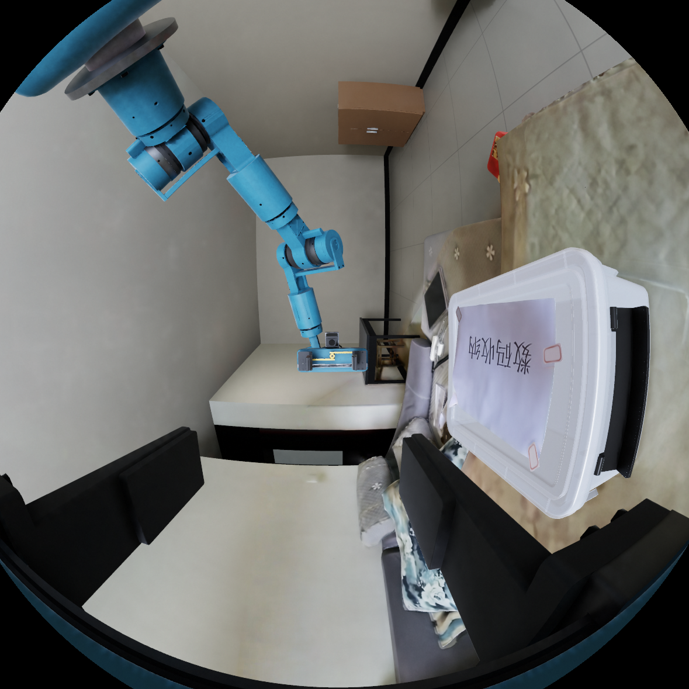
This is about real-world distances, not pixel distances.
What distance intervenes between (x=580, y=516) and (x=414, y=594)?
118.6cm

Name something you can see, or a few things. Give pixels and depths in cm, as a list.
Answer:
- clear plastic lid [533,442]: 20.9 cm
- striped cushion [450,623]: 76.7 cm
- clear plastic box [626,366]: 13.7 cm
- black tablet [435,303]: 173.8 cm

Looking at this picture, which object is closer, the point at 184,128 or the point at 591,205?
the point at 591,205

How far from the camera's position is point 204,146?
362 mm

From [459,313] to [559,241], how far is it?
194 mm

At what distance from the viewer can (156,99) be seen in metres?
0.214

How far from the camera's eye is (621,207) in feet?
0.578

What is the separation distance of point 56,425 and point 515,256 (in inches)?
85.99

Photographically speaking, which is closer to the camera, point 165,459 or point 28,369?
point 165,459

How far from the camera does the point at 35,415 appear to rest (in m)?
0.825

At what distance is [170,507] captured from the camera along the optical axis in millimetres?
63

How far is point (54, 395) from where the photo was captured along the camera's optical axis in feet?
3.260

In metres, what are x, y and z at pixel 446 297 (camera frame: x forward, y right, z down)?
(1.562, 0.600, -0.276)

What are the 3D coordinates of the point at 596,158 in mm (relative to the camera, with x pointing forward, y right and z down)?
(187, 313, -225)

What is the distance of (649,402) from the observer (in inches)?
6.32

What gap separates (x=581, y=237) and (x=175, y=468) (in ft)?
1.459

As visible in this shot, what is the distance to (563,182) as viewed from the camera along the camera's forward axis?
262 mm

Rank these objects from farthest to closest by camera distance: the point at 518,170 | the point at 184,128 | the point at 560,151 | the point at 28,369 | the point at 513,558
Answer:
the point at 28,369 > the point at 518,170 > the point at 184,128 > the point at 560,151 > the point at 513,558
